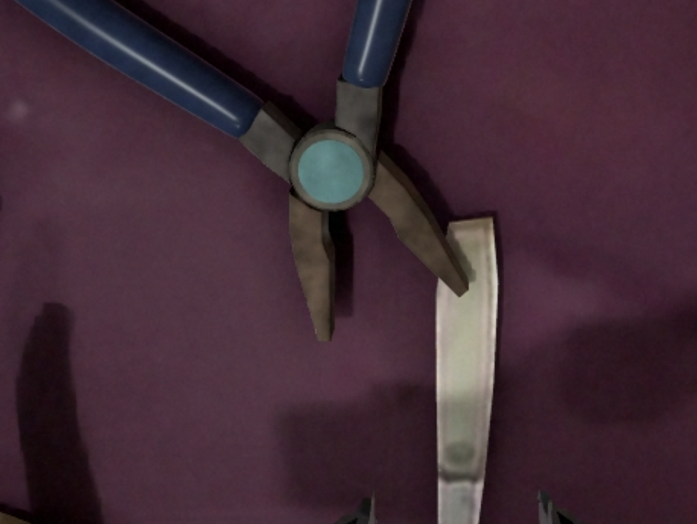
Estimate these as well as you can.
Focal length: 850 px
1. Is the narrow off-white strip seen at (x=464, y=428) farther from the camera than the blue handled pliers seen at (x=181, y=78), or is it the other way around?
Of the narrow off-white strip seen at (x=464, y=428) and the blue handled pliers seen at (x=181, y=78), the one farther from the camera is the narrow off-white strip.
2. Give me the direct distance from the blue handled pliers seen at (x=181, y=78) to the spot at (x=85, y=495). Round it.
The distance of the blue handled pliers seen at (x=181, y=78) from the spot at (x=85, y=495) is about 11 cm.
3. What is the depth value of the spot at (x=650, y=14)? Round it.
In this image, the depth of the spot at (x=650, y=14) is roughly 16 cm.
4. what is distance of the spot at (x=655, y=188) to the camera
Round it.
The camera sees the spot at (x=655, y=188) at a depth of 17 cm.
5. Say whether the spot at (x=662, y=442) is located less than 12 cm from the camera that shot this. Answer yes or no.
No.
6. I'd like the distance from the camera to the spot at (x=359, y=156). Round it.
The distance between the lens and the spot at (x=359, y=156) is 16 cm.
